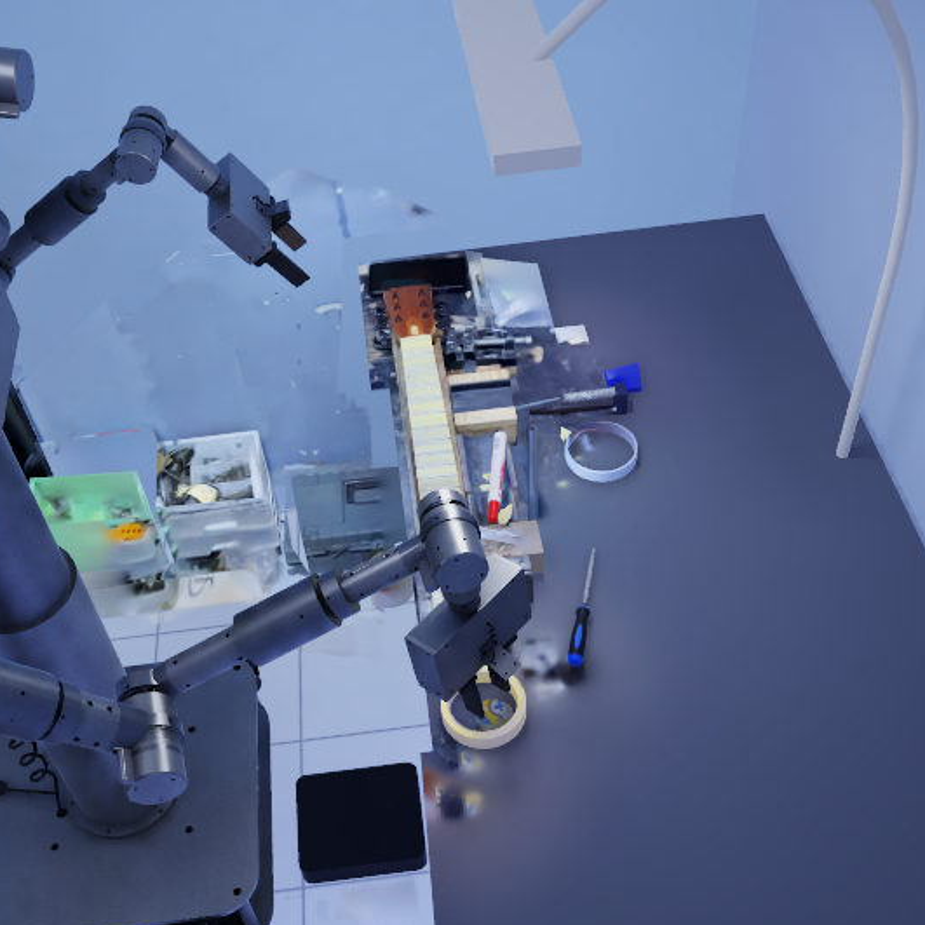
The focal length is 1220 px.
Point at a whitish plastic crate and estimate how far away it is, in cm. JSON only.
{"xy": [237, 507], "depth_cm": 249.6}
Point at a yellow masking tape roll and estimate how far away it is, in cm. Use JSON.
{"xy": [464, 739], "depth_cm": 142.4}
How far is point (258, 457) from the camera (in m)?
2.563
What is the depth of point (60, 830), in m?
2.002
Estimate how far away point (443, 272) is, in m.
2.000
